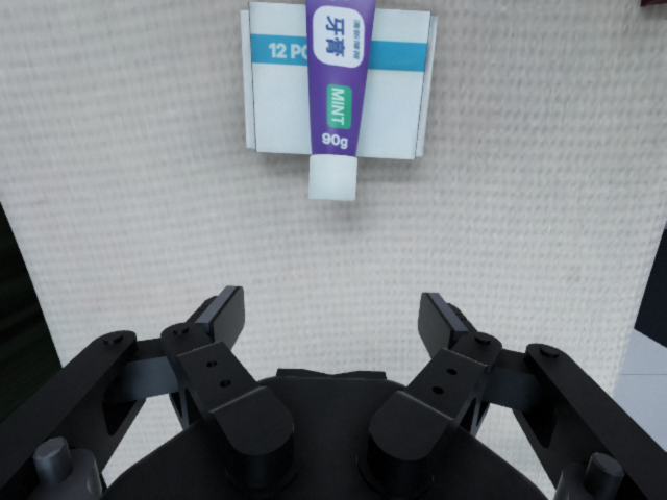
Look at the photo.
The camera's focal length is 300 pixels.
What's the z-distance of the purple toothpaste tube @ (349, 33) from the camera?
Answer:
195 mm
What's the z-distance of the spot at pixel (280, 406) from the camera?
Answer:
62 mm
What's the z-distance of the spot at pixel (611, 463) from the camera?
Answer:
60 mm
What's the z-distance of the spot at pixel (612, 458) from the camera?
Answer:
61 mm
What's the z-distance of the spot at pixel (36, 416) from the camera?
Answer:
67 mm
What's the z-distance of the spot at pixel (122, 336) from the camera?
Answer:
95 mm
